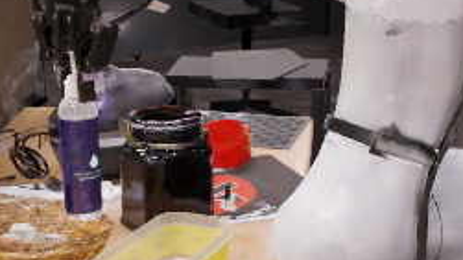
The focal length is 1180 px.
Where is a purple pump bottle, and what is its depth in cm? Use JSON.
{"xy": [76, 198], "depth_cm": 146.1}
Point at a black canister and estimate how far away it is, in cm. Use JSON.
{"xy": [170, 183], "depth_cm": 171.8}
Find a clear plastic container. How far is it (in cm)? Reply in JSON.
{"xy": [166, 246], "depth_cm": 165.4}
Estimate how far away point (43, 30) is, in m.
1.438
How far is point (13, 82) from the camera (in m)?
2.347
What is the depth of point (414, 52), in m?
0.955
